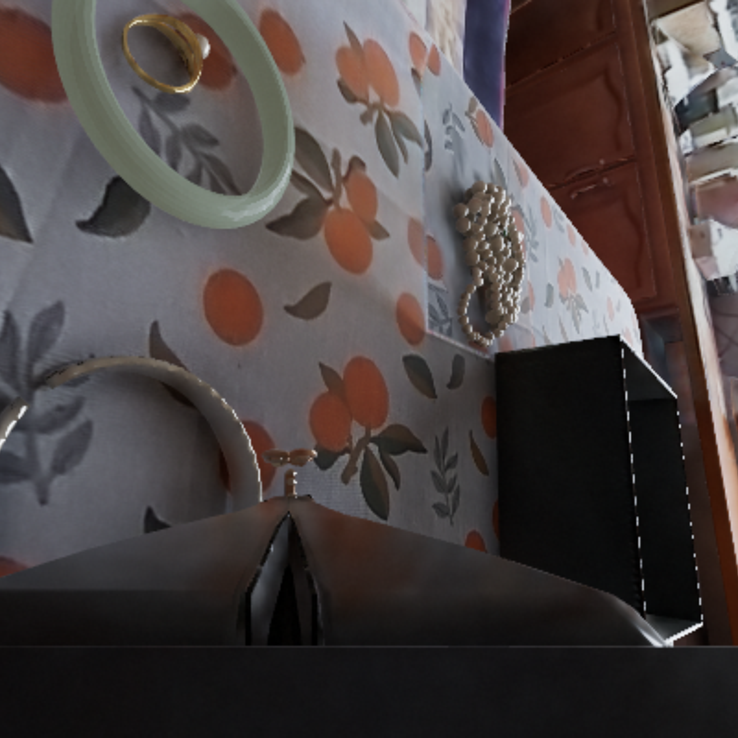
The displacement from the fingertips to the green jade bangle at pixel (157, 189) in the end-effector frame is three centimetres left, seven centimetres up and four centimetres forward.
